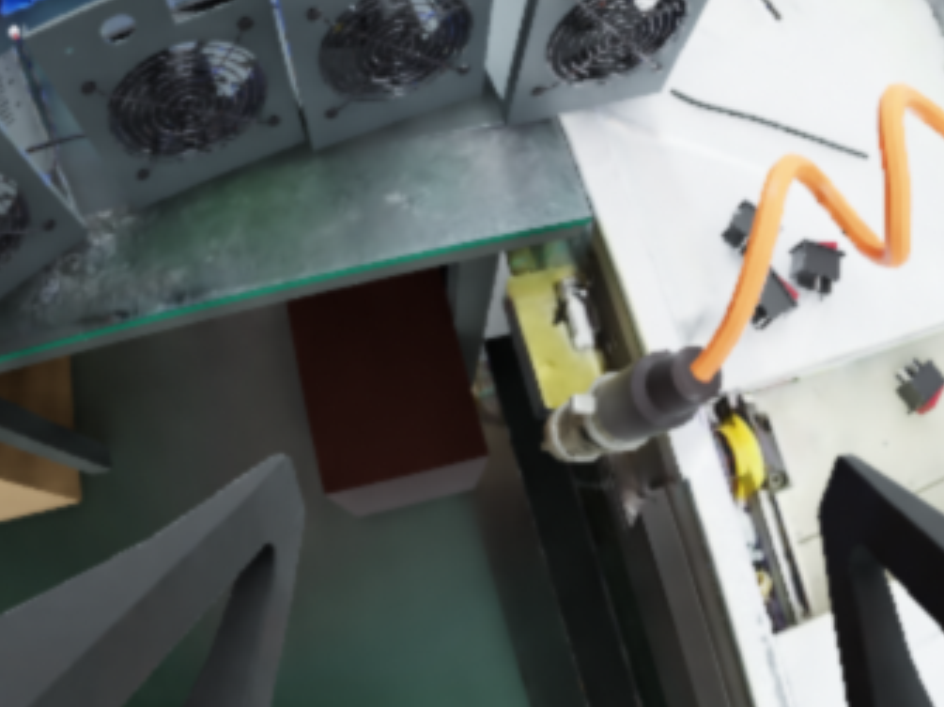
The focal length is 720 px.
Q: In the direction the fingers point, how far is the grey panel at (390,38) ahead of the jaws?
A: 30.5 cm
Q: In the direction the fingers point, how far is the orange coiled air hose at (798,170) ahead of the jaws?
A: 16.0 cm
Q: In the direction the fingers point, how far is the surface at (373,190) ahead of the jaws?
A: 31.4 cm
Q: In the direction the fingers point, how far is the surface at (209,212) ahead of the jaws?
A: 28.9 cm
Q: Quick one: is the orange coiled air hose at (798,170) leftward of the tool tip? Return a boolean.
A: false
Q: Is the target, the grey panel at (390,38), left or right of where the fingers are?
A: left
